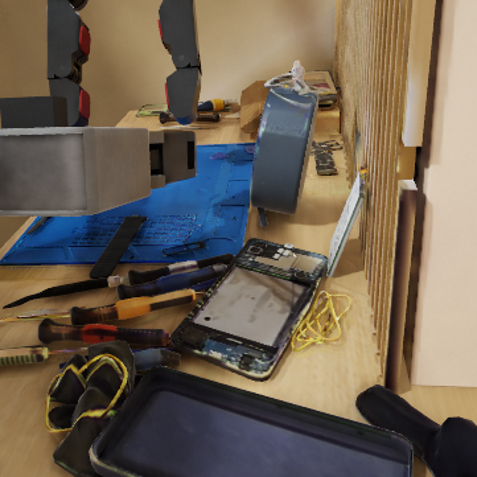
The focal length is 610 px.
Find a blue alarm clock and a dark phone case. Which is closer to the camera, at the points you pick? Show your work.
Blue alarm clock: pixel (299, 109), depth ~ 53.4 cm
Dark phone case: pixel (239, 464), depth ~ 32.6 cm
Compare the depths: 32.6 < 53.4
Answer: dark phone case
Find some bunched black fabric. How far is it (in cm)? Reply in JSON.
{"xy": [111, 365], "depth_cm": 38.8}
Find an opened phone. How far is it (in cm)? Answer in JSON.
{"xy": [276, 292], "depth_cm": 47.2}
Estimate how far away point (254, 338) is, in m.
0.423
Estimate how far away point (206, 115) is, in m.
0.916
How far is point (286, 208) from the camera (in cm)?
56.3
